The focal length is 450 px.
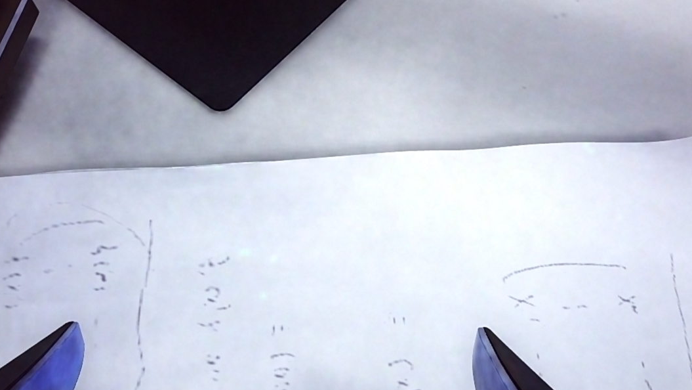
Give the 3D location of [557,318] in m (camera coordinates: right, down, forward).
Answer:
(0.076, 0.045, 0.169)

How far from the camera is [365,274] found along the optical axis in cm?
16.9

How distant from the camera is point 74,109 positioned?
0.20 m

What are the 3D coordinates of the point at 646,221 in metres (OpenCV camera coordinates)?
(0.118, 0.010, 0.183)

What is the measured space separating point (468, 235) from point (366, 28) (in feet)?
0.39

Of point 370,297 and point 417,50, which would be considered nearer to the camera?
point 370,297

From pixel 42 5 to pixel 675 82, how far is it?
316 mm

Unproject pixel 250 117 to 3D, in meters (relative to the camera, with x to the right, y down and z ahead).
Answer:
(-0.043, -0.035, 0.203)

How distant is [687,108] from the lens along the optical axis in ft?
0.72

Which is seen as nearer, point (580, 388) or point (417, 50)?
point (580, 388)

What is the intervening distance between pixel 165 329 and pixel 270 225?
2.03 inches

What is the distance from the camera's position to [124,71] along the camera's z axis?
20.8 cm

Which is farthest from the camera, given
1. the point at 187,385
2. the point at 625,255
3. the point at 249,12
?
the point at 249,12

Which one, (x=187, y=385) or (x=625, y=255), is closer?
(x=187, y=385)

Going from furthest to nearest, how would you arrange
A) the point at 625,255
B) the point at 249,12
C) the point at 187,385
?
the point at 249,12 → the point at 625,255 → the point at 187,385

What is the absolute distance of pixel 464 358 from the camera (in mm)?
162

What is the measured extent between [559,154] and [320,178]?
9.8cm

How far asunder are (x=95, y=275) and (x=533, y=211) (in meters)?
0.17

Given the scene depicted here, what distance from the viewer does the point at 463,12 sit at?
0.23 meters

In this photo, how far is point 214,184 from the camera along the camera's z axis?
17.7cm

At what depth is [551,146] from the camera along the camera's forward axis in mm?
188

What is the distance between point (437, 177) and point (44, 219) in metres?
0.15

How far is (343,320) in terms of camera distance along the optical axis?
0.537ft
